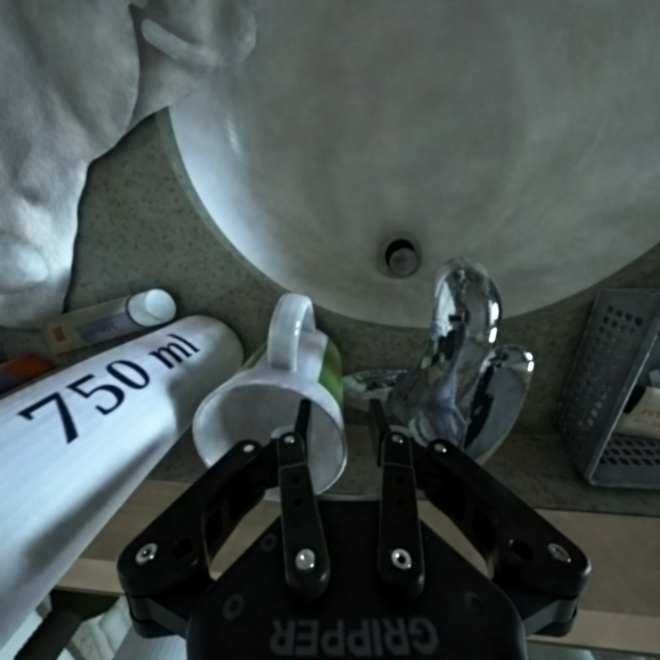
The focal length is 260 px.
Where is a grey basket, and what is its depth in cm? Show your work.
Location: (598, 347)
Opposite edges: (606, 288), (606, 486)
Apparent span = 486 − 288 = 198 px
True span ≈ 15.7 cm
Depth = focal length × true span ÷ apparent span = 260 × 15.7 ÷ 198 = 20.6 cm
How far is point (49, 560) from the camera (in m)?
0.09
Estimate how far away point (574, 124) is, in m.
0.26
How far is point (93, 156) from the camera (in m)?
0.19
